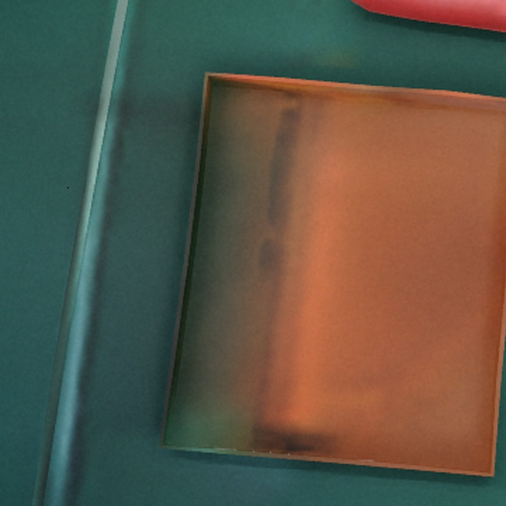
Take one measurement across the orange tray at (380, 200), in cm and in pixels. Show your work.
Physical span ≈ 17.7 cm
Edges: (326, 462), (361, 84)
Span in the image = √((361 − 326)² + (462 − 84)²) = 380 px
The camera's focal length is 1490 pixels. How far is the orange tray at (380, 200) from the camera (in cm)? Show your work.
Depth = focal length × physical span / span in the image = 1490 × 17.7 / 380 = 69.4 cm
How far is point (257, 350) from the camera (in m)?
0.688
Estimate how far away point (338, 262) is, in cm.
69.4
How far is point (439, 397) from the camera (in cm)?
68.8
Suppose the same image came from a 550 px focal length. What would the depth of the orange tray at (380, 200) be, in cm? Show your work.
Depth = focal length × physical span / span in the image = 550 × 17.7 / 380 = 25.6 cm
